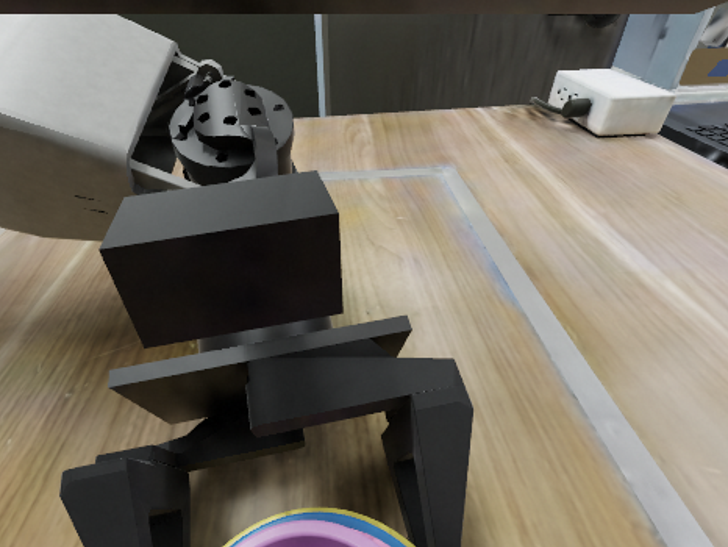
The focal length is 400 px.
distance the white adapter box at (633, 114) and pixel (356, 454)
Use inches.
Estimated: 20.4 in.

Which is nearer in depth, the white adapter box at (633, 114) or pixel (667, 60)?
Looks like the white adapter box at (633, 114).

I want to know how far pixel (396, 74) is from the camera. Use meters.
About 1.524 m.

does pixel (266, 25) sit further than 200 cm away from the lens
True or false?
False.

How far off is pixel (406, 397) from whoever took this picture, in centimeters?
Roughly 13.3 cm from the viewpoint.

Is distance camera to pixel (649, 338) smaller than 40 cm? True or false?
True.

